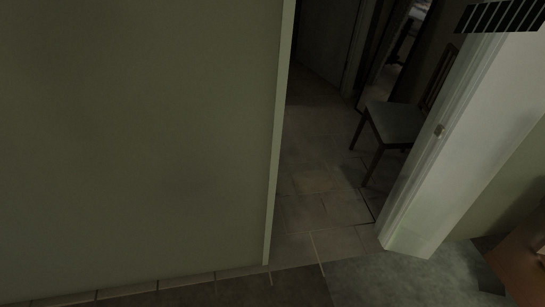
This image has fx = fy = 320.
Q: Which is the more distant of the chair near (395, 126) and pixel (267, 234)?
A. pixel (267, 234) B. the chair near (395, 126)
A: B. the chair near (395, 126)
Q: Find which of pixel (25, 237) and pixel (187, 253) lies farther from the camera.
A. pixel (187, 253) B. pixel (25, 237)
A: A. pixel (187, 253)
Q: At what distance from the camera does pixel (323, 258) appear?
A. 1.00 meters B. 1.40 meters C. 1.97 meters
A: C. 1.97 meters
